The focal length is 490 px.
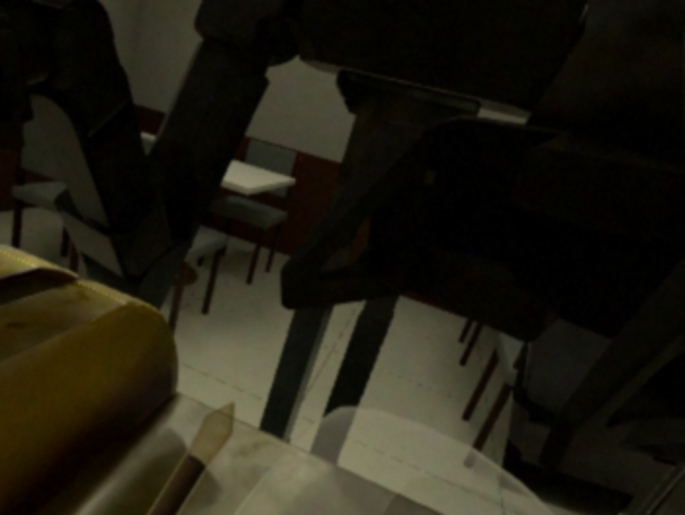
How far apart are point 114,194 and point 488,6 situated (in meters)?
0.398

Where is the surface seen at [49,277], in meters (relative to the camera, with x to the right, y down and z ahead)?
(-0.196, 0.013, 0.289)

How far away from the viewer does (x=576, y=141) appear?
17.0 centimetres

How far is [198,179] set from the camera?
567 millimetres

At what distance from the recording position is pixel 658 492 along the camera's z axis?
0.388 metres

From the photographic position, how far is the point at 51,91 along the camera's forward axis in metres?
0.365

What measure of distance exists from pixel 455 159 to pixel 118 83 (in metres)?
0.326

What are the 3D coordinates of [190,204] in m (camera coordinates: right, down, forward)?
(-0.198, -0.064, 0.585)

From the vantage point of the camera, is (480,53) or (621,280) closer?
(621,280)

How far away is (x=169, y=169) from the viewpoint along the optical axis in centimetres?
57.6

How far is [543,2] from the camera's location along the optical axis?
0.504 m

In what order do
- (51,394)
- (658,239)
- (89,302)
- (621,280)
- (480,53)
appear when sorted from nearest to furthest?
(658,239) < (621,280) < (51,394) < (89,302) < (480,53)

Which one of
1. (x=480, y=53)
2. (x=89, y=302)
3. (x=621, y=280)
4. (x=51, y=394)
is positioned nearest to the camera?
(x=621, y=280)

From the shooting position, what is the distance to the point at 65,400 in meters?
0.235

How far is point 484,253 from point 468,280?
2.2 centimetres

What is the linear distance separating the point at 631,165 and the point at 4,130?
302 mm

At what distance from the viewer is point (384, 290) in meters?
0.197

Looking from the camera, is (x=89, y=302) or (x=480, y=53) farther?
(x=480, y=53)

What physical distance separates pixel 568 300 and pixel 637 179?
0.188 feet

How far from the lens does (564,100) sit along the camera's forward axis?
0.598 feet

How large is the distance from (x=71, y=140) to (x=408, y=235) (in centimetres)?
33.5

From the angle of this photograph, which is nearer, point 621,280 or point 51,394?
point 621,280

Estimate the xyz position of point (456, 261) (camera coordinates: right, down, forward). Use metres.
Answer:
(0.039, 0.003, 0.198)
